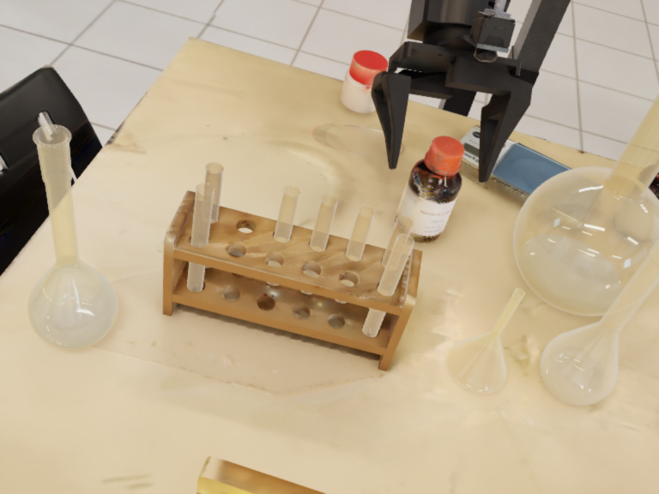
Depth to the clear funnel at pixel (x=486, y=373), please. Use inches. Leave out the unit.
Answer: 21.4
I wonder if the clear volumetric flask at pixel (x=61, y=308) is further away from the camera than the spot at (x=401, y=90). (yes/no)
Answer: no
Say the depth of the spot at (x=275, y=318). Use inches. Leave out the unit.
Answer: 20.9
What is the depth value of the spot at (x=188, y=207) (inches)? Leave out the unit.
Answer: 20.1
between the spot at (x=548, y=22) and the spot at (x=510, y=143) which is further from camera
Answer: spot at (x=548, y=22)
